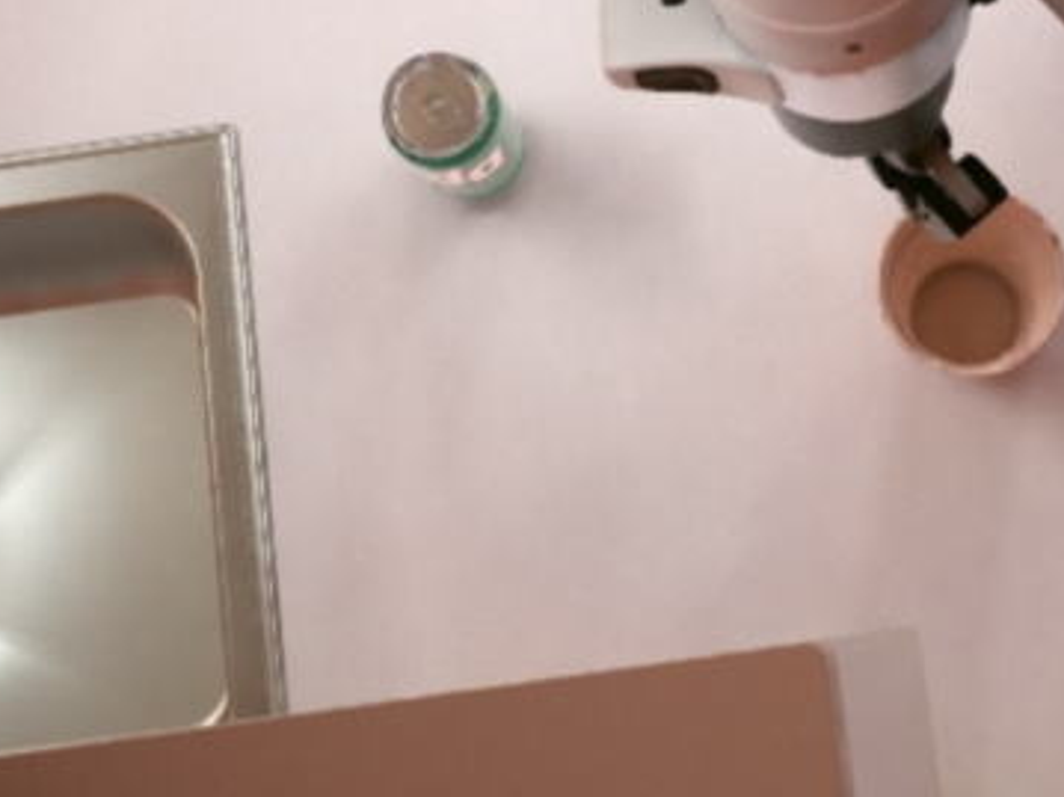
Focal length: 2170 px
- How wide is the green can seen at (449, 102) from the gripper's point of view?
(A) 3 cm
(B) 2 cm
(C) 1 cm
(D) 5 cm
- D
- Please report the distance between the lens and the green can seen at (449, 102).
(A) 101 cm
(B) 144 cm
- A
